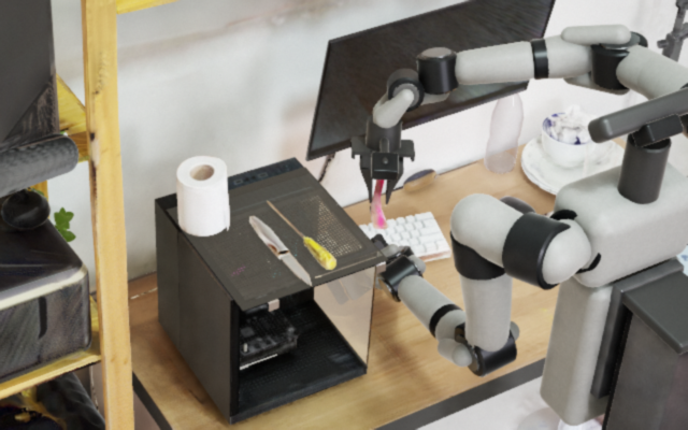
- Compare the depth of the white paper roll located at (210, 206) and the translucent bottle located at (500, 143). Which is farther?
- The translucent bottle.
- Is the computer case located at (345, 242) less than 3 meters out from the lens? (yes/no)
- Yes.
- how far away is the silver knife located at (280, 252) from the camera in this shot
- 2.44 meters.
